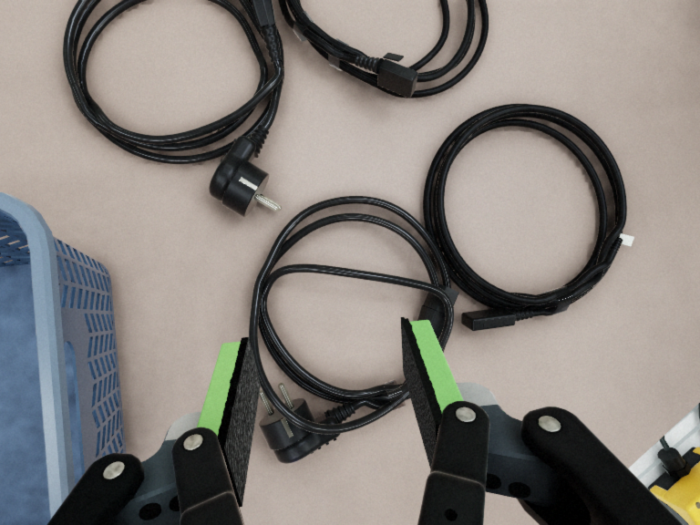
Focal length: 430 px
The distance from the camera to the black coiled cable seen at (297, 425) is 27.7 cm.
From where the picture was taken, pixel (693, 0) is about 41.5 cm away.
From the camera's viewpoint, the closer of pixel (407, 291) and pixel (483, 388) is pixel (483, 388).
The extra depth of pixel (372, 482) over pixel (565, 459) is 23.1 cm.
In this image, the depth of pixel (83, 398) is roughly 22.2 cm.
The black coiled cable seen at (297, 425) and pixel (83, 398) are 12.5 cm apart.
From the lens, pixel (606, 410) is about 36.9 cm away.
The real-world distance between pixel (693, 0) and pixel (407, 291) is approximately 38.4 cm.
